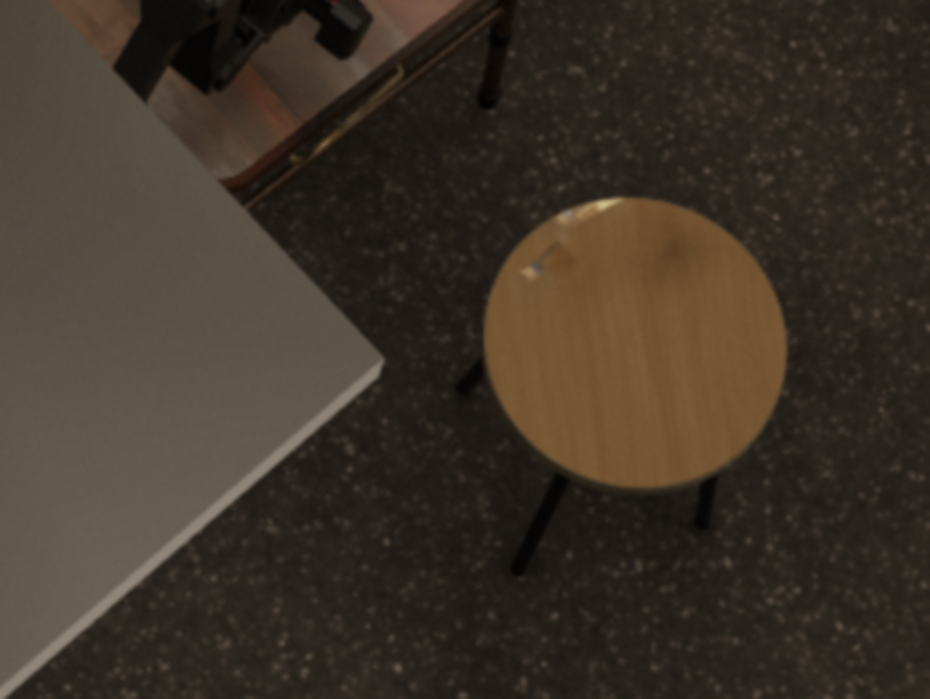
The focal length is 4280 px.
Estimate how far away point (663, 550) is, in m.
5.085
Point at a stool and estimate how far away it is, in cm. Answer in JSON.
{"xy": [606, 300], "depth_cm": 471.4}
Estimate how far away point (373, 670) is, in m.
5.018
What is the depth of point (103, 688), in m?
4.995
